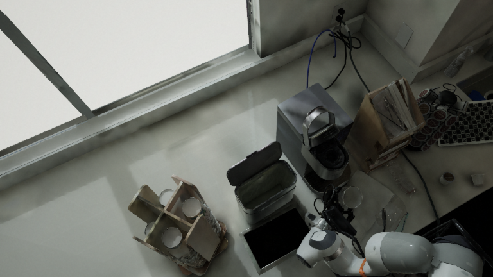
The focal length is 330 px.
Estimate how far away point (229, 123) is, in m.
1.65
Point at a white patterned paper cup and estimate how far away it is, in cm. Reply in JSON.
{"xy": [354, 193], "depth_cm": 137.5}
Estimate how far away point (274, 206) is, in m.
1.36
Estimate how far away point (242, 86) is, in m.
1.75
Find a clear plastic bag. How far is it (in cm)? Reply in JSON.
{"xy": [399, 179], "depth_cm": 145.4}
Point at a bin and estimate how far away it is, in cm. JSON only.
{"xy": [269, 174], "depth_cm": 134.7}
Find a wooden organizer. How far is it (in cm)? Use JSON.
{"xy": [359, 143], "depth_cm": 141.5}
